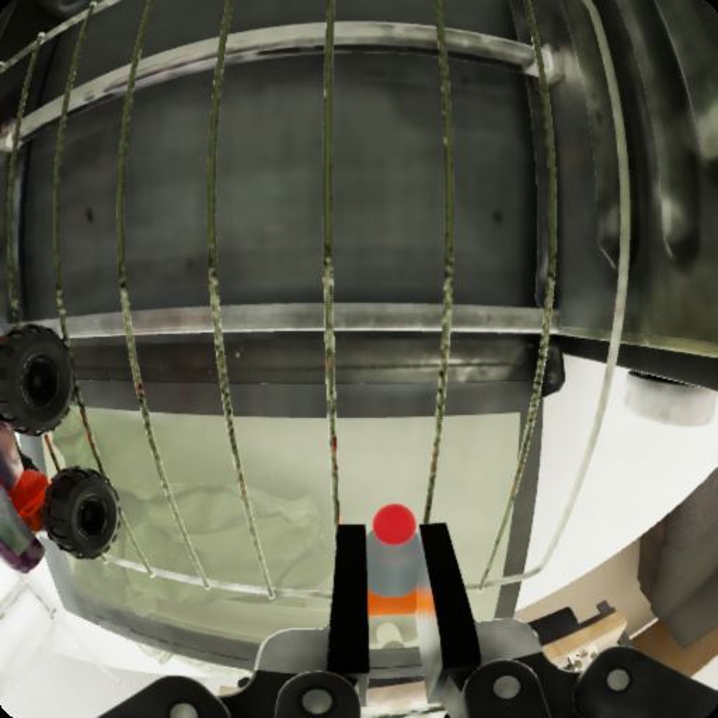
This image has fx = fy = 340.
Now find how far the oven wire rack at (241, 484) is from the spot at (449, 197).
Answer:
81 mm
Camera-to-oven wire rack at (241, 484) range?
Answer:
79 mm
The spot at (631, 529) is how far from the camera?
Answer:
199 mm
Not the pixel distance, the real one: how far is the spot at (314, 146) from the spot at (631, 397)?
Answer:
149 mm
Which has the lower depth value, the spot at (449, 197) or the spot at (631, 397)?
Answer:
the spot at (449, 197)
